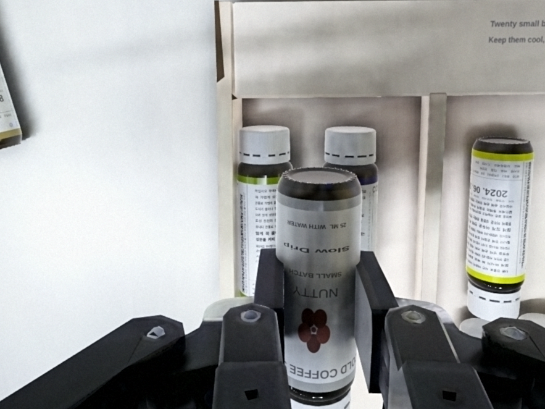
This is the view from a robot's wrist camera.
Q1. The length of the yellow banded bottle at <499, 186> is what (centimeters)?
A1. about 6.5 centimeters

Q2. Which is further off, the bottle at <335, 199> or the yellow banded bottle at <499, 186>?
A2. the yellow banded bottle

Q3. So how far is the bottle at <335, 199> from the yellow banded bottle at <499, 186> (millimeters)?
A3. about 105 millimeters

